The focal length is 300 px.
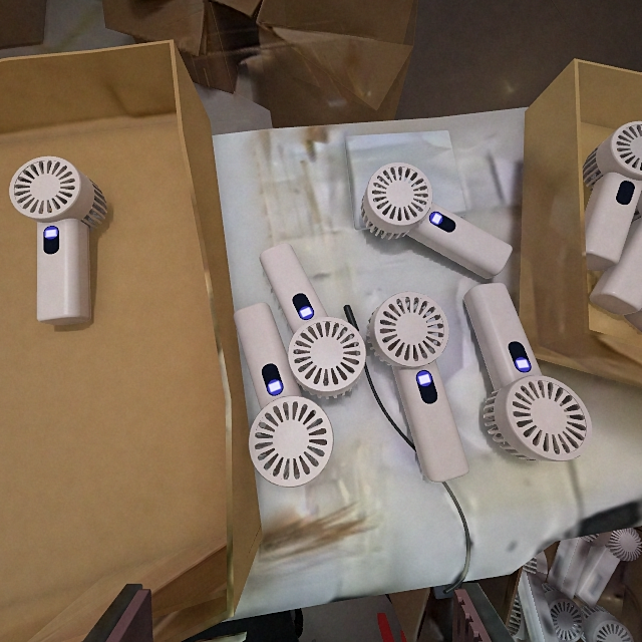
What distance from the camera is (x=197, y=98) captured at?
0.312 meters

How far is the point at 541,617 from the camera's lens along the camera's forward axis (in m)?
0.415

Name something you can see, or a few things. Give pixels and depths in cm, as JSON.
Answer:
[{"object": "mini fan", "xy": [503, 326], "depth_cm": 24.9}]

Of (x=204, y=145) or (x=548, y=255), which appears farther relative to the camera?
(x=204, y=145)

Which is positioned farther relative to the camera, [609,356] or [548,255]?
[548,255]

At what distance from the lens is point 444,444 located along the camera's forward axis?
224 millimetres

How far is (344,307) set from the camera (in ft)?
0.927

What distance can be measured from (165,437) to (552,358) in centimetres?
33.9

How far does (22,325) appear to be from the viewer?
0.886 ft

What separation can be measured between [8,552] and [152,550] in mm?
106

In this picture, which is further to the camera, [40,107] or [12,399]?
[40,107]

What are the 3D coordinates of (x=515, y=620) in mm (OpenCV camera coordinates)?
(296, 456, 456)

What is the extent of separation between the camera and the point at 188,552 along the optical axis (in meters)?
0.216

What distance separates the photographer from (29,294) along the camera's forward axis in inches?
10.97

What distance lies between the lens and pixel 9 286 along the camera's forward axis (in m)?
0.281

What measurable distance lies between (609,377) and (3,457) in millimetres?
515

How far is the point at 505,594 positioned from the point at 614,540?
0.805ft

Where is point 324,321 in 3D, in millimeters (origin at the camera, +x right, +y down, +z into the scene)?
(3, 0, 235)
